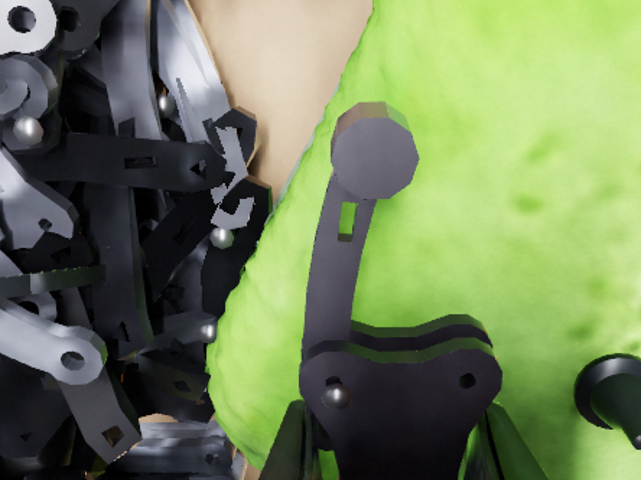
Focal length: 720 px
point (32, 387) depth from viewpoint	0.14 m.
nearer item, point (611, 418) vs the dark grey linkage near (442, 369)	The dark grey linkage near (442, 369).
Distance (the dark grey linkage near (442, 369), point (469, 203))	0.03 m.
depth to point (428, 12)	0.11 m.
line length point (32, 387) to point (428, 12)	0.10 m.
which farther point (338, 41) vs point (469, 203)	Point (338, 41).
depth of point (155, 252)	0.14 m.
